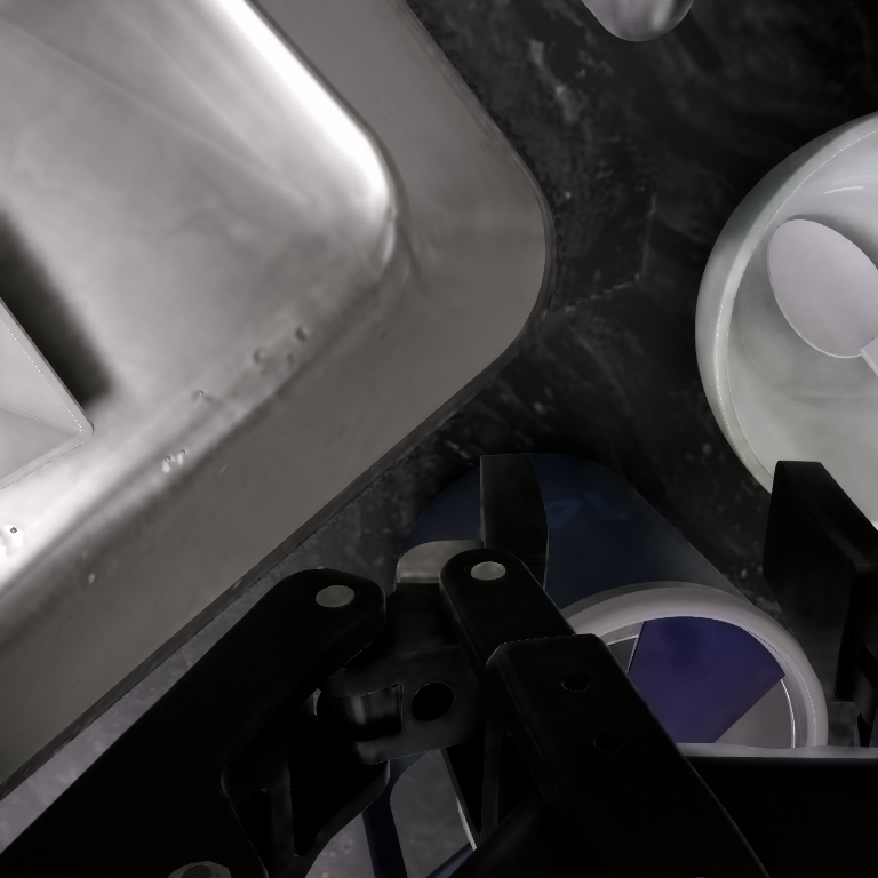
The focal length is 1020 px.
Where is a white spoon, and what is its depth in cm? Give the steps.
Pixel: (843, 324)
Edges: (822, 225), (822, 351)
Span in the image = 351 - 225 = 126 px
True span: about 3.7 cm
Depth = focal length * true span / span in the image = 1020 * 3.7 / 126 = 30.0 cm
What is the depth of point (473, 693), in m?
0.124
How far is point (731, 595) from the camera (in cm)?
23.2
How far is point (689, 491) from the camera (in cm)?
33.1
